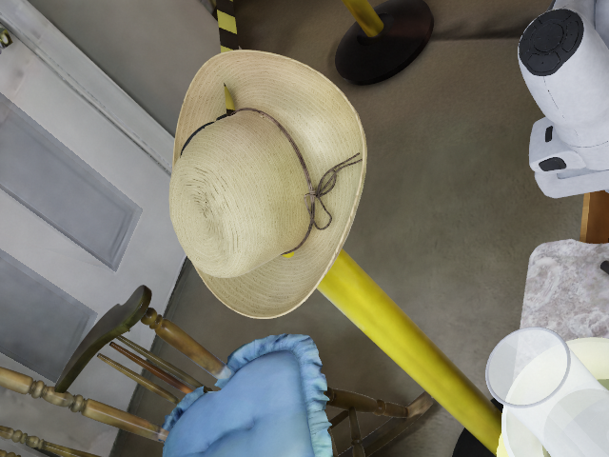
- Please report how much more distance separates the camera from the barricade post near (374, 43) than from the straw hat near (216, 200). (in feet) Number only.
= 5.3
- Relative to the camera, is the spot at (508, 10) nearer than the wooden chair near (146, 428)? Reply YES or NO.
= NO
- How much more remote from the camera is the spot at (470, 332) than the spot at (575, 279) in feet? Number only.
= 2.4
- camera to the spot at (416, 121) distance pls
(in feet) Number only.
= 7.5
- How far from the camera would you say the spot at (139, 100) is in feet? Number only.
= 8.0
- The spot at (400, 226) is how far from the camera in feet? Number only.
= 6.9
